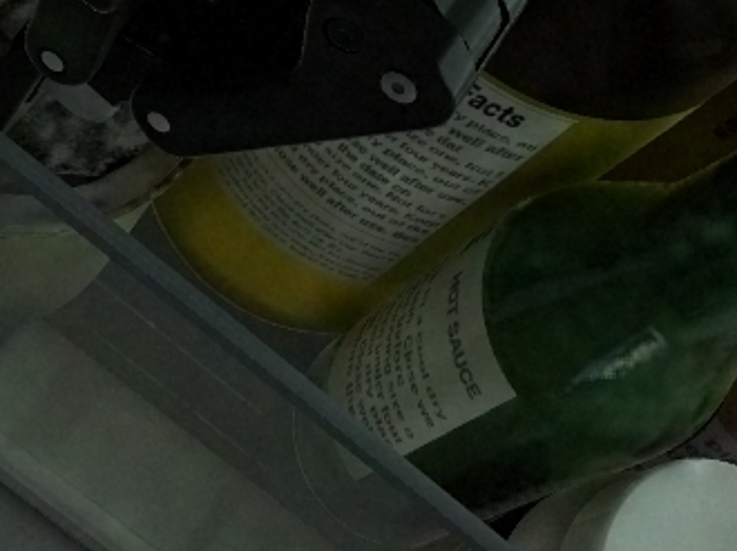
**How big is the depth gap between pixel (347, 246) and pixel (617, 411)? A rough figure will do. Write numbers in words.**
Two inches

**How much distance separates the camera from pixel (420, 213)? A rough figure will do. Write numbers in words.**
Twelve inches

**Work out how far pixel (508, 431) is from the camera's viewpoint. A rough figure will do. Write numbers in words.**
Eleven inches

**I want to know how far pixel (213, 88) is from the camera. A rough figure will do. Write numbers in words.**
Nine inches

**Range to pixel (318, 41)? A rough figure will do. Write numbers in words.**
Nine inches

